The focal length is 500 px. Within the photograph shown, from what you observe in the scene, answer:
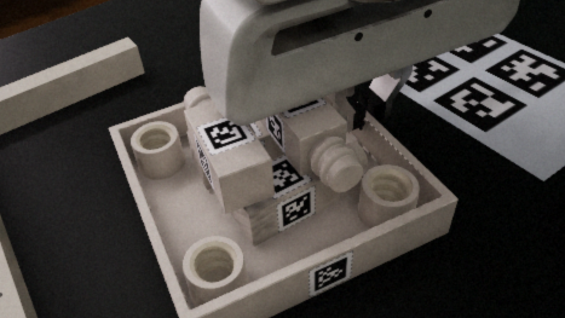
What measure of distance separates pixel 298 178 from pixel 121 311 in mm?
125

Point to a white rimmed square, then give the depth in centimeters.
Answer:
(320, 258), 26.1 centimeters

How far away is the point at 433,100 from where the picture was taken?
1.289ft

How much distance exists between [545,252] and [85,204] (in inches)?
11.22

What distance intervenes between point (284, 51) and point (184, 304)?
0.448 ft

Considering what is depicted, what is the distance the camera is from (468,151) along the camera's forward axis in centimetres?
35.4

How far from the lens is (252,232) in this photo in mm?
287

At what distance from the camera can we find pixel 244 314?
258mm

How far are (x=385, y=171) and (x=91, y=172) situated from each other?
8.13 inches

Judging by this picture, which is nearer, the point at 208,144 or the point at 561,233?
the point at 208,144

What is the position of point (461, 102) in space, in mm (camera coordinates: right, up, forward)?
(135, 44, 391)

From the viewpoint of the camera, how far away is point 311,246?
296 millimetres

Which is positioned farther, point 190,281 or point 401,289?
point 401,289

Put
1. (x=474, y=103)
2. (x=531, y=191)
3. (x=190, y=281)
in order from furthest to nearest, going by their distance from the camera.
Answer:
(x=474, y=103) > (x=531, y=191) > (x=190, y=281)

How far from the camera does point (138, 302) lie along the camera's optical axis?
281 millimetres

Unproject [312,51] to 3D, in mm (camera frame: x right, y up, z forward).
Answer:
(16, 57, 263)

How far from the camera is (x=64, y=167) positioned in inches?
14.16

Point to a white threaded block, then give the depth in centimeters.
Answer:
[298, 138], 27.4 centimeters

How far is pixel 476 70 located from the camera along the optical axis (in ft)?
1.37
